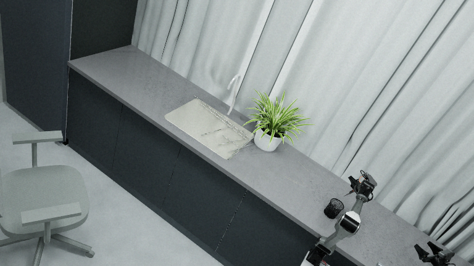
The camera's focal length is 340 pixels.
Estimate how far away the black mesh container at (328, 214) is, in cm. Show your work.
Physical size ≈ 13.0 cm
Edge pixels: (326, 216), (340, 200)
Size in pixels = √((340 − 326)² + (216 − 200)²) = 21 px
Depth = focal length × physical size / size in pixels = 340 × 13.0 / 21 = 210.5 cm
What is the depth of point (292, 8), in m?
2.213
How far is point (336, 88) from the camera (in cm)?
227.2
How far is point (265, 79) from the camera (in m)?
2.509
